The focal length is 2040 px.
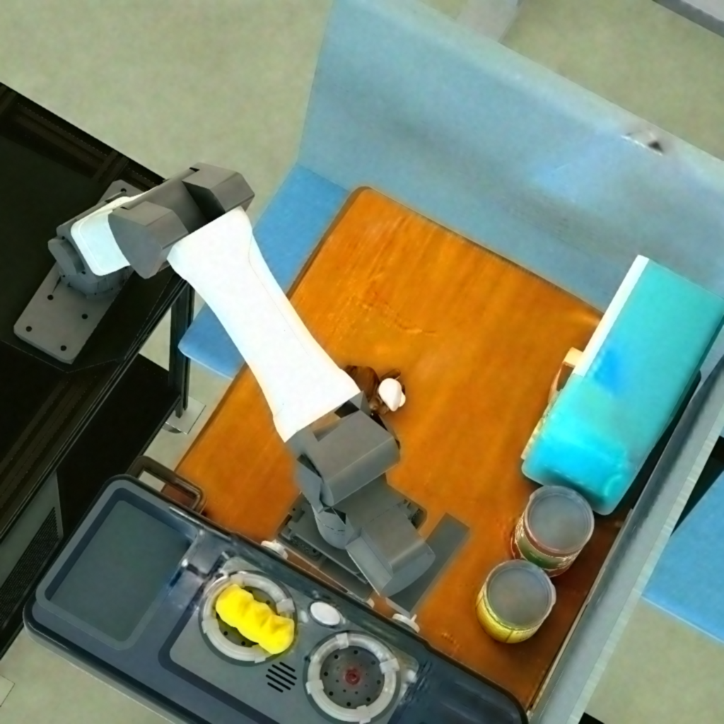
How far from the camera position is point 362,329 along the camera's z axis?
82.00 inches

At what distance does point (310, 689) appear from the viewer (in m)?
1.884

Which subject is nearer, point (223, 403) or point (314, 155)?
point (223, 403)

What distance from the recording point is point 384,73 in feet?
7.062

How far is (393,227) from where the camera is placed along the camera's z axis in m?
2.131

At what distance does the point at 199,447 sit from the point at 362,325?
0.213 metres

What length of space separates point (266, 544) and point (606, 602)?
329 mm

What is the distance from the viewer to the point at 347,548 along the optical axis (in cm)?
167.6

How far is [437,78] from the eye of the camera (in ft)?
6.953

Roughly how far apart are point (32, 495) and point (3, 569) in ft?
0.886

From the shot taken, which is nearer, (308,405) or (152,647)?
(308,405)

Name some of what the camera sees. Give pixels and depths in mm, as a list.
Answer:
- yellow lumpy cylinder (255,621): 1881 mm

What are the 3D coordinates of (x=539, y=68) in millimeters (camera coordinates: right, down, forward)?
(181, -298, 2077)

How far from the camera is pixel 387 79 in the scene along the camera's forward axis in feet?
7.075

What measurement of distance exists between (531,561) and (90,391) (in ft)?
1.548

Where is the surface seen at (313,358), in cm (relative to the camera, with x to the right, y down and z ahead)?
(-3.8, -0.3, 162.2)

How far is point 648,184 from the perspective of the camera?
6.850ft

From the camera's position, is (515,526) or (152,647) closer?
(152,647)
